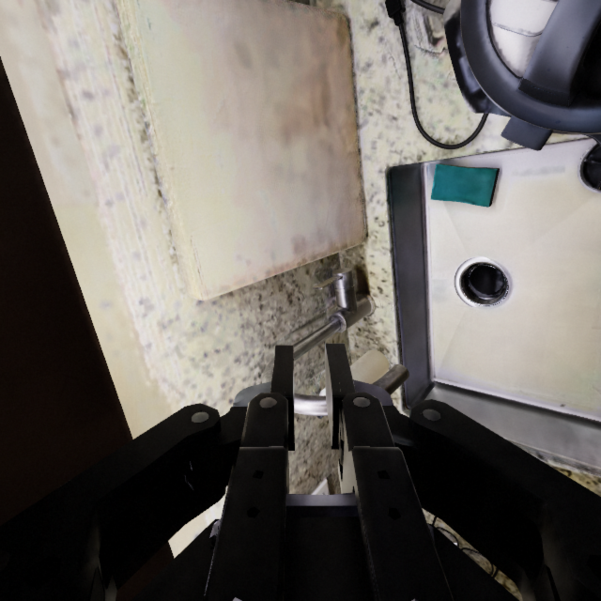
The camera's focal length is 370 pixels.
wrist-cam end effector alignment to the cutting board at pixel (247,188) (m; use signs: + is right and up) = (-0.08, +0.04)
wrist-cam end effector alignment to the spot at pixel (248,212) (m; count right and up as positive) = (-0.08, +0.01)
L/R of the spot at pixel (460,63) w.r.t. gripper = right
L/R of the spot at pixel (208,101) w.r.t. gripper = left
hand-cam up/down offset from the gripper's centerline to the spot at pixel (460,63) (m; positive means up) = +0.17
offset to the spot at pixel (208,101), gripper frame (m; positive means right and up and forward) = (-0.12, +0.15, +0.39)
